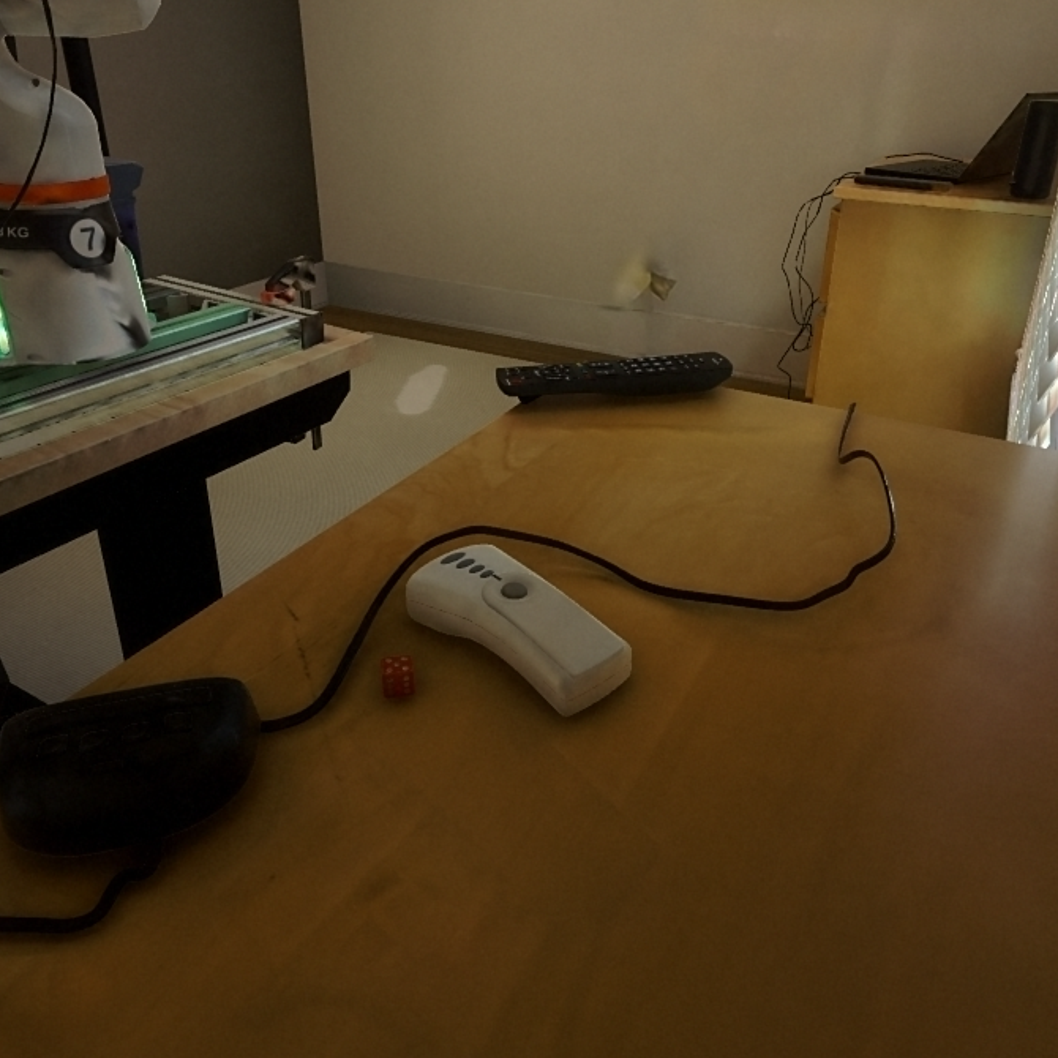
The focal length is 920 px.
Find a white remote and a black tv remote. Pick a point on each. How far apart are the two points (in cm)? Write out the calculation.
White remote: pixel (572, 673), depth ≈ 43.3 cm
Black tv remote: pixel (529, 384), depth ≈ 78.0 cm
Gap in the image plane ≈ 17.1 cm
Depth gap = 78.0 − 43.3 = 34.7 cm
Straight-line distance = √(gap in the image plane² + depth gap²) = √(17.1² + 34.7²) = 38.7 cm
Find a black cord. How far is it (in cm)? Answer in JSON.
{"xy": [618, 570], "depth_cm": 55.0}
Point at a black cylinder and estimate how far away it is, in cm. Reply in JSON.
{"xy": [1049, 117], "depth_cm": 175.4}
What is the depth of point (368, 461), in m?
2.43
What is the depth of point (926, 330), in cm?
193.5
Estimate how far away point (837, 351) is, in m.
2.03
